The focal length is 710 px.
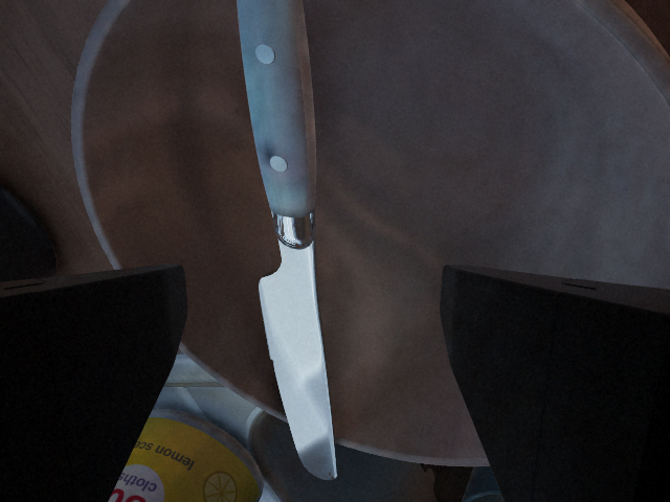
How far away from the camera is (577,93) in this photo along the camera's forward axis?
231 millimetres

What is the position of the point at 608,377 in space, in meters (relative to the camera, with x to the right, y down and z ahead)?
(0.026, 0.012, 0.068)

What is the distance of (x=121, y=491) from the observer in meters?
0.410

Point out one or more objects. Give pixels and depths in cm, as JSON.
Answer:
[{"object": "knife", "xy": [277, 136], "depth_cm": 17.9}]

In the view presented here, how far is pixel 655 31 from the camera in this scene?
223 mm

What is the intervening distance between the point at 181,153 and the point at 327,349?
98 millimetres

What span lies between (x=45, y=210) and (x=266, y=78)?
0.261m

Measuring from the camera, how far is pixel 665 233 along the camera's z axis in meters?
0.206

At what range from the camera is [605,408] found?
69 millimetres

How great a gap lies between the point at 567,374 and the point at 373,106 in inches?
8.00

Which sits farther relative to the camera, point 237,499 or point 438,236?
point 237,499

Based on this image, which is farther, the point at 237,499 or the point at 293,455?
the point at 293,455

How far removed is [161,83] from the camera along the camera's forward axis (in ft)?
0.772

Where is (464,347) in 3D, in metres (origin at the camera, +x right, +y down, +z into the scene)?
(0.021, 0.016, 0.114)

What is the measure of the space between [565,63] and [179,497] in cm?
32.2

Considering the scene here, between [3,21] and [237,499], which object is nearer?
[3,21]

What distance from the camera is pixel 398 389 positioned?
27.8 cm

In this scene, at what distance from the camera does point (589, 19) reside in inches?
7.56
